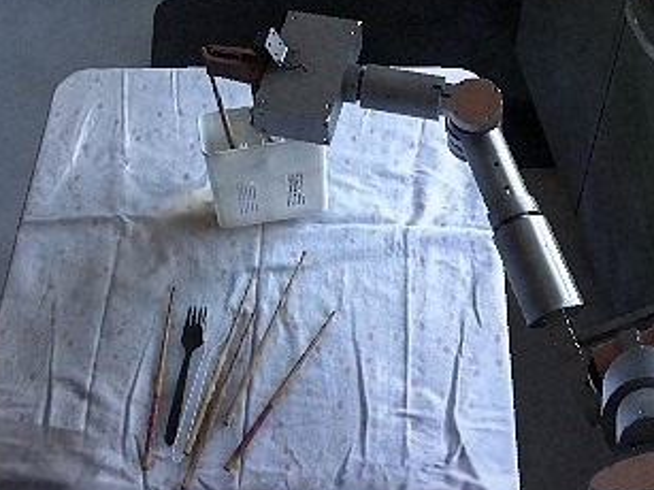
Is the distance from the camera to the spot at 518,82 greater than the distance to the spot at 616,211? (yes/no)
yes
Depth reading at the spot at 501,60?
8.3 feet
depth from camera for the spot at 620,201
6.1 feet
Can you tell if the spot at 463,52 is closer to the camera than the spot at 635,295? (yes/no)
no
